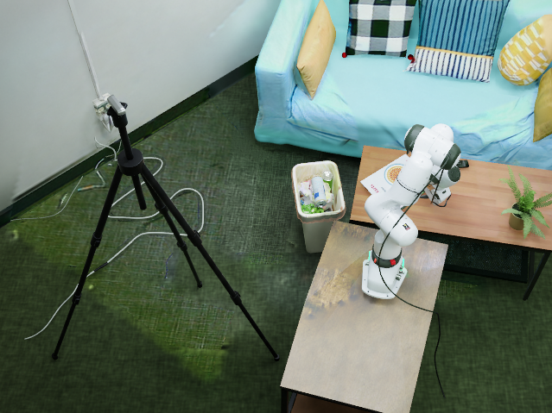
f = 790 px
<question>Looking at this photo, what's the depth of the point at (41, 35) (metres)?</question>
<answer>3.69 m</answer>
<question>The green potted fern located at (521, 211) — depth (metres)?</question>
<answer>3.52 m</answer>
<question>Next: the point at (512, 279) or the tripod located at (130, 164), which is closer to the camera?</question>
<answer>the tripod located at (130, 164)</answer>
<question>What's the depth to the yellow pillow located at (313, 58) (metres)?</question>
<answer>4.07 m</answer>
